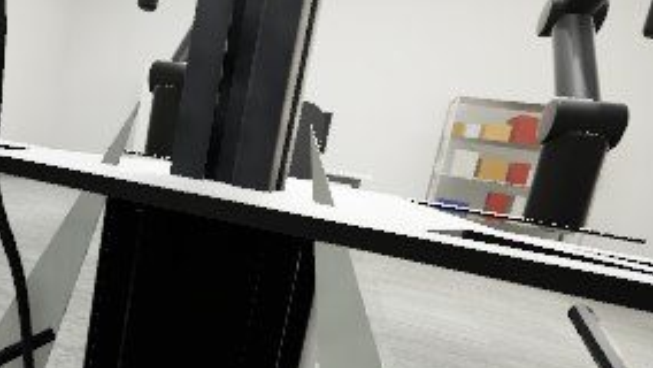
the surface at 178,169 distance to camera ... 163 mm.
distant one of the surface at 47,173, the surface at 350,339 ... The surface at 350,339.
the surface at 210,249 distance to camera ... 156 mm.
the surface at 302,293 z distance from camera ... 154 mm.
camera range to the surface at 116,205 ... 155 mm.
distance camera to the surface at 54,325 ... 155 mm.
